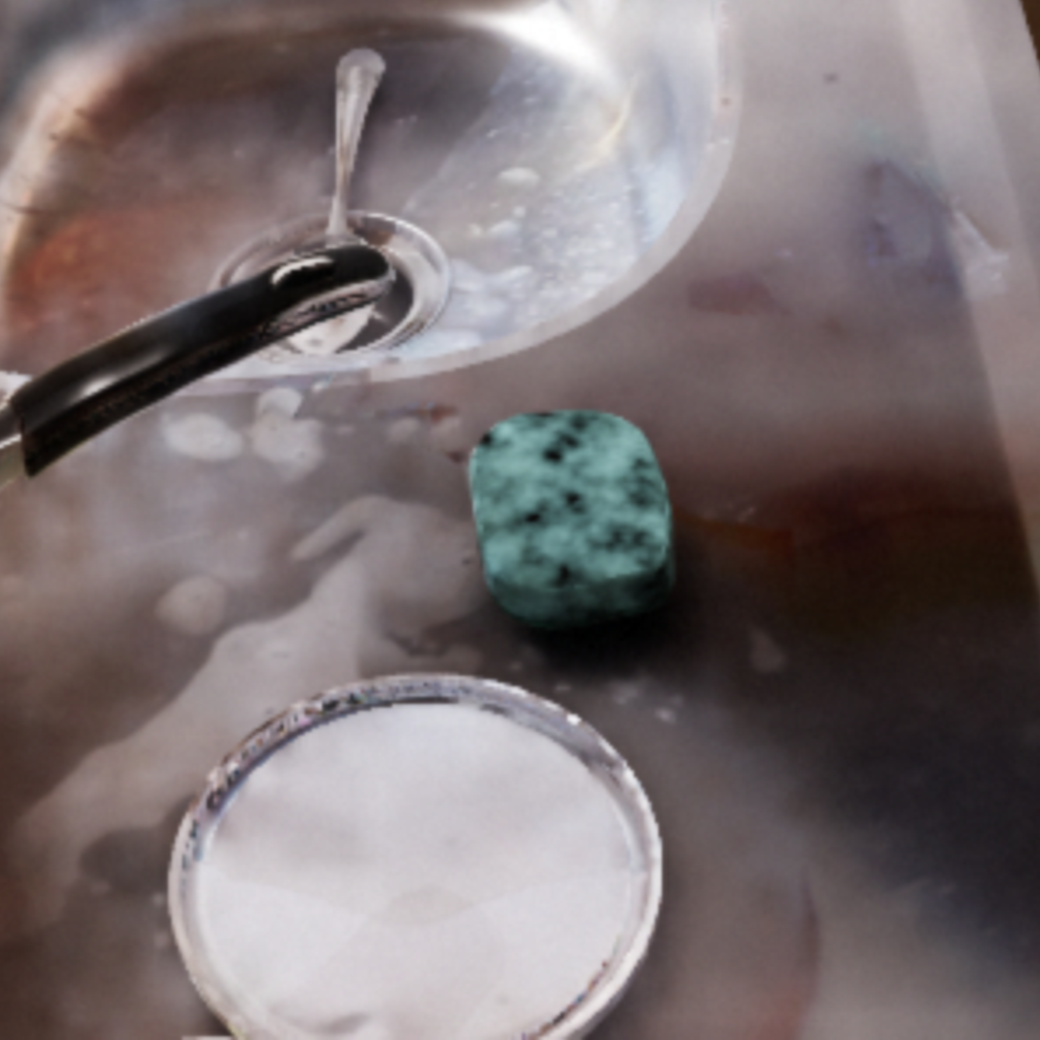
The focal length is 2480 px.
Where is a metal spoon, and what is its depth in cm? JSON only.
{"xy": [351, 106], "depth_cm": 112.2}
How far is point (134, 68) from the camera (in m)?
1.178
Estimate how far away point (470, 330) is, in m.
1.011
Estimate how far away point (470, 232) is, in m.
1.059
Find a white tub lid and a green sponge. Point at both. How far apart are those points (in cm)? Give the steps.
White tub lid: pixel (313, 824), depth ≈ 64.8 cm
Green sponge: pixel (555, 534), depth ≈ 69.4 cm
Difference across the image ≈ 10.0 cm
Depth difference = 69.4 - 64.8 = 4.6 cm
Total distance = sqrt(difference across the image^2 + depth difference^2) = sqrt(10.0^2 + 4.6^2) = 11.0 cm
